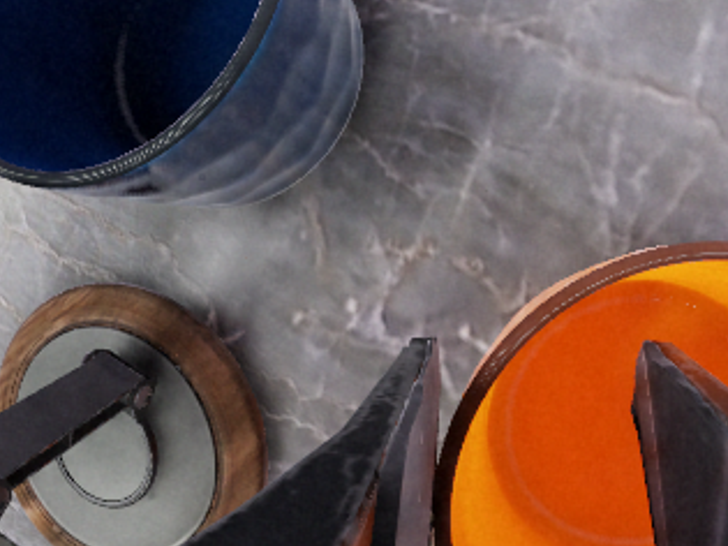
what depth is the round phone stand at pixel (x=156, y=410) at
About 0.201 metres from the camera.
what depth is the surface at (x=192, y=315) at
About 0.205 metres from the camera.
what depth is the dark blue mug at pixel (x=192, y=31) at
About 0.201 metres from the camera.
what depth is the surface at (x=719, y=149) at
About 0.179 metres from the camera.
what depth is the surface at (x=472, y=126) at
About 0.193 metres from the camera.
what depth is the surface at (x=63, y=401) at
About 0.169 metres from the camera.
